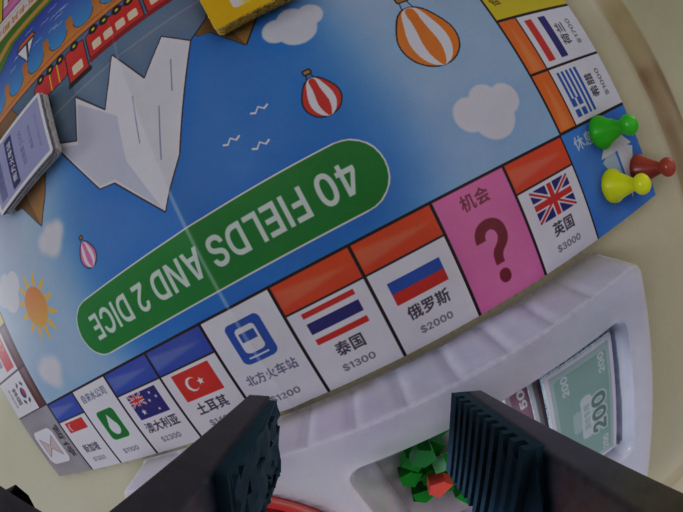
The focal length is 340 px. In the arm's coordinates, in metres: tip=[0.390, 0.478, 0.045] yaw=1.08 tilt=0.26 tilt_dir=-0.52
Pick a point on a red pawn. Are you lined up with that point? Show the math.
Red pawn: pixel (652, 166)
Where the gripper would land: (359, 355)
Error right in the image ≈ 0.144 m
Error up in the image ≈ 0.088 m
Image right, in the arm's axes = (cos(yaw), sin(yaw)) = (cos(1.08), sin(1.08)) = (0.471, 0.882)
Image up, in the arm's axes = (-sin(yaw), cos(yaw)) = (-0.882, 0.471)
Move = error right × image right + error up × image up = 0.144 × (0.471, 0.882) + 0.088 × (-0.882, 0.471) = (-0.010, 0.168) m
Target = tip + move = (0.390, 0.478) + (-0.010, 0.168) = (0.380, 0.646) m
Length of the move = √((-0.010)² + 0.168²) = 0.168 m
Lined up (within 0.02 m)? 0.168 ≥ 0.02, so no
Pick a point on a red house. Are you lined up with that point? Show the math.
Red house: pixel (434, 480)
Where the gripper would land: (359, 355)
Error right in the image ≈ 0.037 m
Error up in the image ≈ -0.062 m
Image right, in the arm's axes = (cos(yaw), sin(yaw)) = (cos(1.08), sin(1.08)) = (0.471, 0.882)
Image up, in the arm's axes = (-sin(yaw), cos(yaw)) = (-0.882, 0.471)
Move = error right × image right + error up × image up = 0.037 × (0.471, 0.882) + (-0.062) × (-0.882, 0.471) = (0.072, 0.003) m
Target = tip + move = (0.390, 0.478) + (0.072, 0.003) = (0.462, 0.481) m
Length of the move = √(0.072² + 0.003²) = 0.072 m
Lined up (within 0.02 m)? 0.072 ≥ 0.02, so no
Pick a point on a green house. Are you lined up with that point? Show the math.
Green house: pixel (427, 454)
Where the gripper would land: (359, 355)
Error right in the image ≈ 0.029 m
Error up in the image ≈ -0.042 m
Image right, in the arm's axes = (cos(yaw), sin(yaw)) = (cos(1.08), sin(1.08)) = (0.471, 0.882)
Image up, in the arm's axes = (-sin(yaw), cos(yaw)) = (-0.882, 0.471)
Move = error right × image right + error up × image up = 0.029 × (0.471, 0.882) + (-0.042) × (-0.882, 0.471) = (0.051, 0.006) m
Target = tip + move = (0.390, 0.478) + (0.051, 0.006) = (0.441, 0.484) m
Length of the move = √(0.051² + 0.006²) = 0.051 m
Lined up (within 0.02 m)? 0.051 ≥ 0.02, so no
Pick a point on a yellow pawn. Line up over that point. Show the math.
Yellow pawn: pixel (616, 181)
Where the gripper would land: (359, 355)
Error right in the image ≈ 0.120 m
Error up in the image ≈ 0.079 m
Image right, in the arm's axes = (cos(yaw), sin(yaw)) = (cos(1.08), sin(1.08)) = (0.471, 0.882)
Image up, in the arm's axes = (-sin(yaw), cos(yaw)) = (-0.882, 0.471)
Move = error right × image right + error up × image up = 0.120 × (0.471, 0.882) + 0.079 × (-0.882, 0.471) = (-0.013, 0.143) m
Target = tip + move = (0.390, 0.478) + (-0.013, 0.143) = (0.377, 0.621) m
Length of the move = √((-0.013)² + 0.143²) = 0.144 m
Lined up before the move (within 0.02 m)? 0.144 ≥ 0.02, so no
